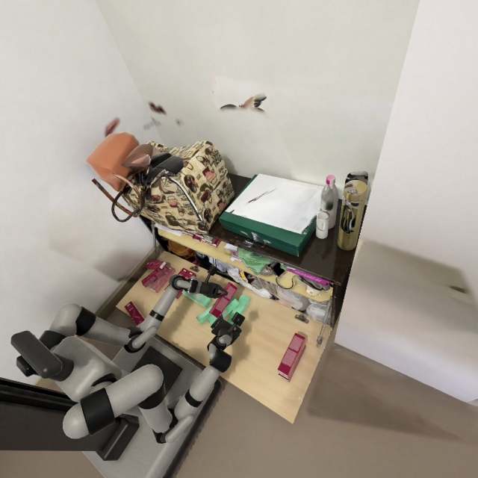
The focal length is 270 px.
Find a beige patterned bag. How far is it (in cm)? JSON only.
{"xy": [202, 176], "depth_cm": 107.9}
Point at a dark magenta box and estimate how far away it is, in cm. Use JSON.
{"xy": [290, 359], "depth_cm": 112.8}
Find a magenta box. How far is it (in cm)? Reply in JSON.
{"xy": [215, 308], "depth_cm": 127.8}
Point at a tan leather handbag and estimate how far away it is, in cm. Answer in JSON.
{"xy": [133, 157], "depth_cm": 97.4}
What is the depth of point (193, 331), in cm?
140.9
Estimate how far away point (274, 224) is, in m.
1.075
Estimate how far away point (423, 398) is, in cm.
108.1
